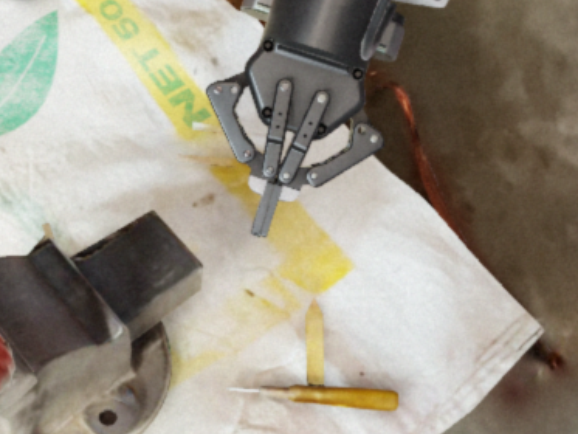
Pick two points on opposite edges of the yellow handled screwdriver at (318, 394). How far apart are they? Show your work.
Real span: about 13.2 cm
Edges: (226, 387), (398, 401)
Span in pixels = sqrt((398 - 226)^2 + (401 - 387)^2) = 173 px
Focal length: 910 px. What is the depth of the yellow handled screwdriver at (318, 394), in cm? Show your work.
Distance from the camera = focal length * real span / span in pixels = 910 * 13.2 / 173 = 69.4 cm
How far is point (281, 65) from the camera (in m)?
0.60
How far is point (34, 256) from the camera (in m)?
0.62
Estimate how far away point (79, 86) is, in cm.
80.4
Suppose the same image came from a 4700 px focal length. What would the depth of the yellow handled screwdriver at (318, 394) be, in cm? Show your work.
Distance from the camera = focal length * real span / span in pixels = 4700 * 13.2 / 173 = 358.6 cm
